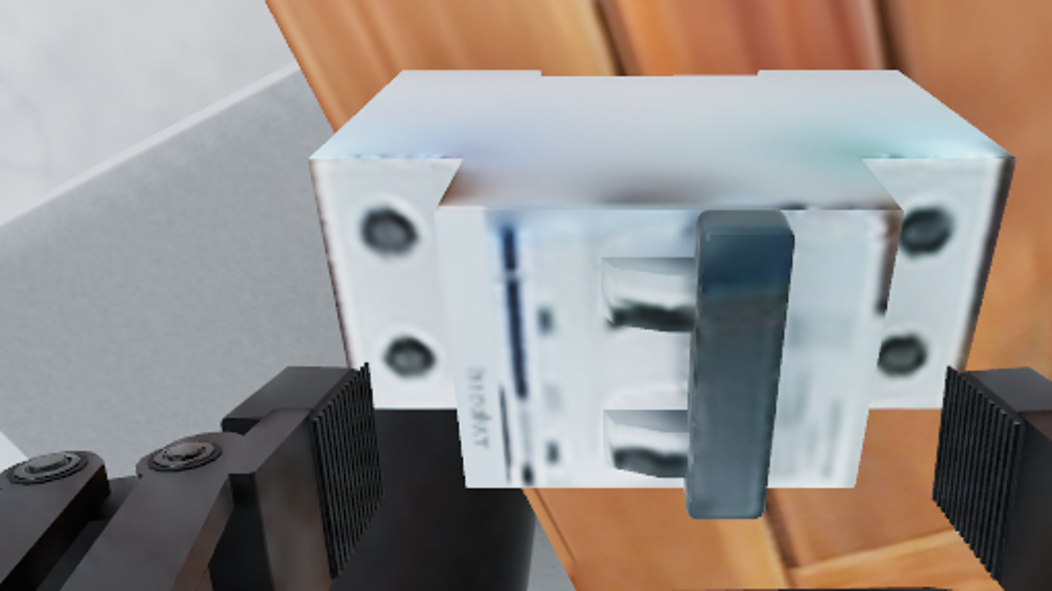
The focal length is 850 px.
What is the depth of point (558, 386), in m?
0.104
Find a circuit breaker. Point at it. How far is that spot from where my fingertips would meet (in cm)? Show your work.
Where the fingertips would meet: pixel (657, 427), depth: about 10.0 cm
Circuit breaker: pixel (729, 289), depth: about 9.0 cm
Forward = object depth - fingertip depth = 9.0 - 10.0 = -1.0 cm
Right of the fingertips: about 0.7 cm
Down from the fingertips: about -1.5 cm
Total distance = sqrt(forward^2 + right^2 + down^2) = sqrt((-1.0)^2 + 0.7^2 + (-1.5)^2) = 1.9 cm
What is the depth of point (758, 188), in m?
0.098
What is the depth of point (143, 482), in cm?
6.5
